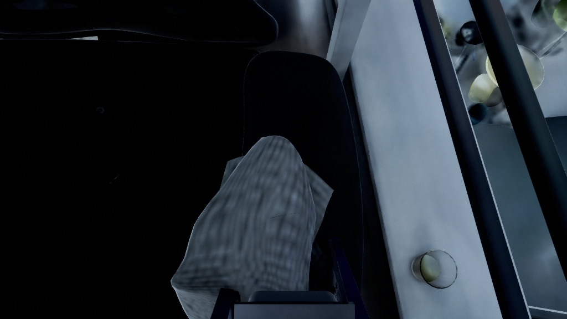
What's the depth to the dark metal railing @ (501, 45) (meters)? No need to be exact. Answer in a sentence.
The camera's distance to the dark metal railing @ (501, 45) comes out to 0.53 meters.

distance from camera to the clear cup @ (433, 268) (meters)? No need to be exact. Answer in a sentence.
The image puts the clear cup @ (433, 268) at a depth of 0.74 meters.

Measured from the camera, is the surface at (77, 236) farther than the surface at (312, 108)? (Y/N)
Y

camera to the surface at (234, 24) distance pls
(Unit: meters) No need to be exact. Answer in a sentence.
The estimated depth of the surface at (234, 24) from the camera is 0.40 meters.

the surface at (350, 161) further from lens than the surface at (92, 45)
(Y/N)
N

